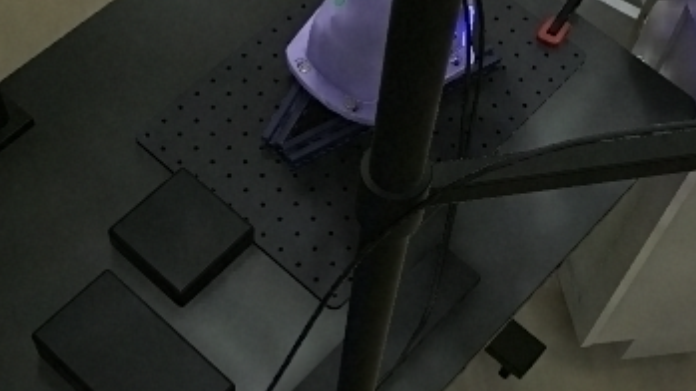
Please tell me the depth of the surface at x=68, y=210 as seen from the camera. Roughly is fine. About 1.2 m.
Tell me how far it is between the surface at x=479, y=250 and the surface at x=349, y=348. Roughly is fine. About 0.4 m.
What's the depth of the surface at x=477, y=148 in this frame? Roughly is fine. About 1.3 m.
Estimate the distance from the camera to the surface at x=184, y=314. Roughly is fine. About 1.2 m.
